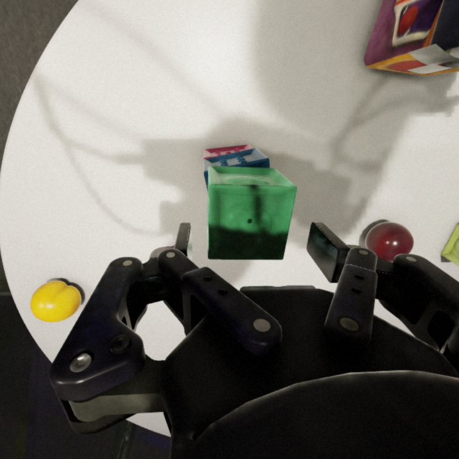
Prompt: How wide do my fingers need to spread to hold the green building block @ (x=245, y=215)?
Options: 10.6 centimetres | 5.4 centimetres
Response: 5.4 centimetres

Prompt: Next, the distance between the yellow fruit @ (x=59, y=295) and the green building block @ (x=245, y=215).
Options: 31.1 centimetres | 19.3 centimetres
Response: 31.1 centimetres

